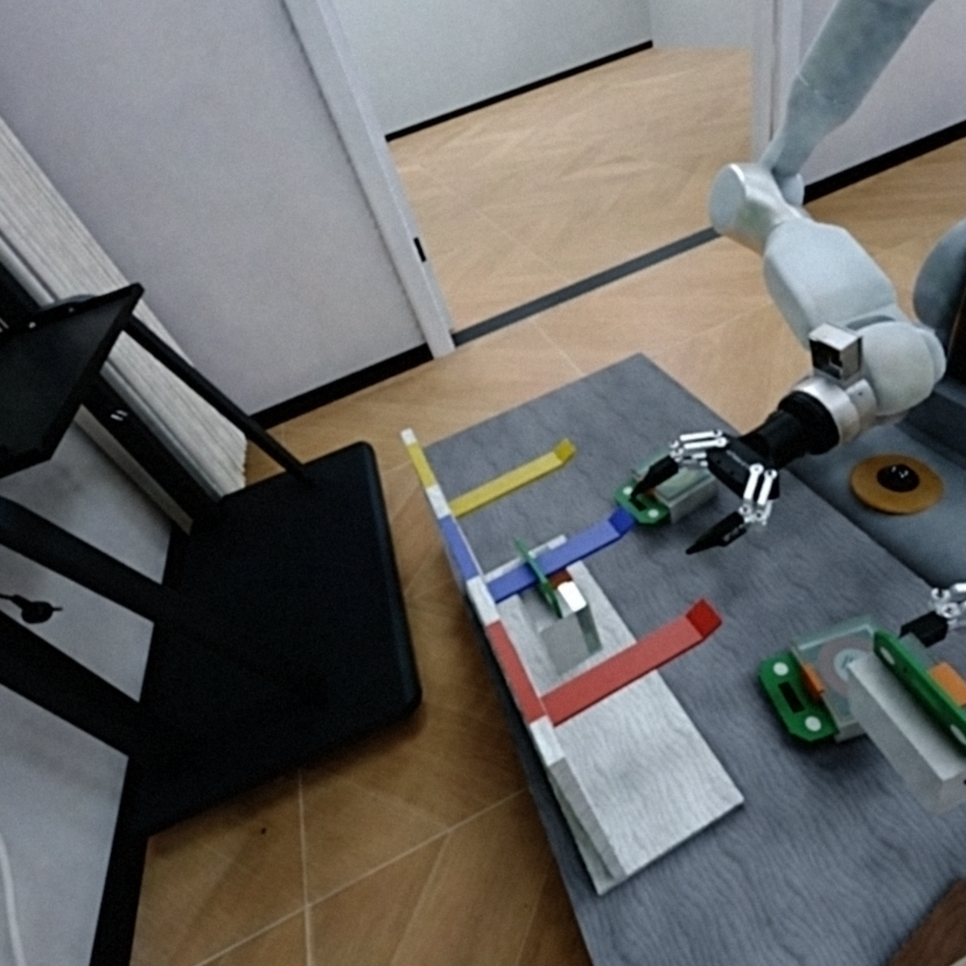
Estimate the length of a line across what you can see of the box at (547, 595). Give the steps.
True span ≈ 12.9 cm
Edges: (515, 539), (585, 660)
Span in the image = √((585 - 515)² + (660 - 539)²) = 140 px
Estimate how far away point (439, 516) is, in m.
0.45
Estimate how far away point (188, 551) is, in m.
1.18
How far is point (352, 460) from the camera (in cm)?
127.6
